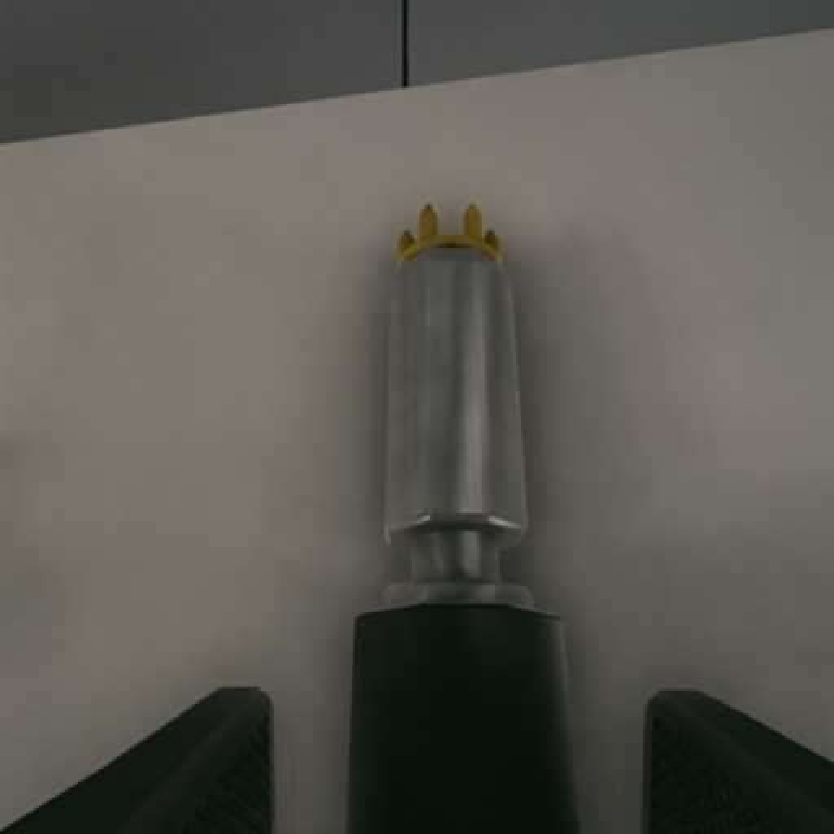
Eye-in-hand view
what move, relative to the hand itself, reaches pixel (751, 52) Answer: right: 71 mm, up: 116 mm and forward: 85 mm
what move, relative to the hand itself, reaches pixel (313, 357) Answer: left: 23 mm, up: 47 mm and forward: 49 mm
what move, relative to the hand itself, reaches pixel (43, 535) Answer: left: 65 mm, up: 18 mm and forward: 33 mm
